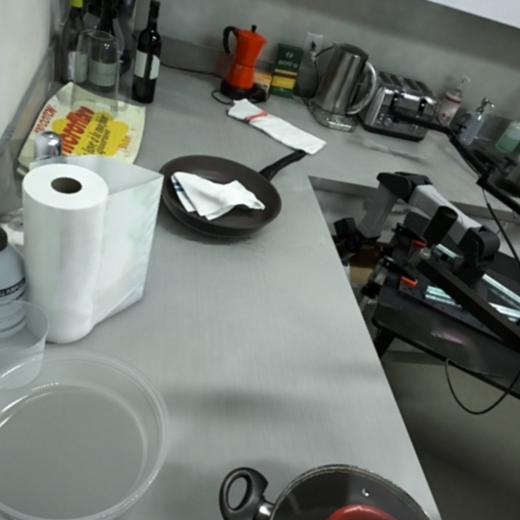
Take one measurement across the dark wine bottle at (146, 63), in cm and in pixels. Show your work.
Real size ≈ 30.2 cm
Opposite edges: (141, 103), (155, 0)
Size in the image = √((155 - 141)² + (103 - 0)²) = 104 px
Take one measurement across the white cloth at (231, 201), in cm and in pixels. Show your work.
Real size ≈ 22.1 cm
Opposite edges: (176, 193), (264, 206)
Size in the image = √((264 - 176)² + (206 - 193)²) = 89 px
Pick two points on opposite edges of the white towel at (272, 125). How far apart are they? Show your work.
Real size ≈ 33.9 cm
Opposite edges: (233, 104), (318, 150)
Size in the image = √((318 - 233)² + (150 - 104)²) = 97 px
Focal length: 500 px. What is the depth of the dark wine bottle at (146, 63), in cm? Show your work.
Depth = focal length × real size / size in the image = 500 × 30.2 / 104 = 145.2 cm
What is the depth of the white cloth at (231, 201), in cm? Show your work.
Depth = focal length × real size / size in the image = 500 × 22.1 / 89 = 124.2 cm
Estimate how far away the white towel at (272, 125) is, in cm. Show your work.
Depth = focal length × real size / size in the image = 500 × 33.9 / 97 = 174.7 cm
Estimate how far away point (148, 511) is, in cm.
67.8
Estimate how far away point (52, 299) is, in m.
0.773
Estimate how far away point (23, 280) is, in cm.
77.6
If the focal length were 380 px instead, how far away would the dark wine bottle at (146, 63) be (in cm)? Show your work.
Depth = focal length × real size / size in the image = 380 × 30.2 / 104 = 110.3 cm
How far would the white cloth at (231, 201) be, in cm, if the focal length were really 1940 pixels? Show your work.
Depth = focal length × real size / size in the image = 1940 × 22.1 / 89 = 481.7 cm
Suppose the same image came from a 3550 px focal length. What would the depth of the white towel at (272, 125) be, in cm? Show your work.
Depth = focal length × real size / size in the image = 3550 × 33.9 / 97 = 1240.7 cm
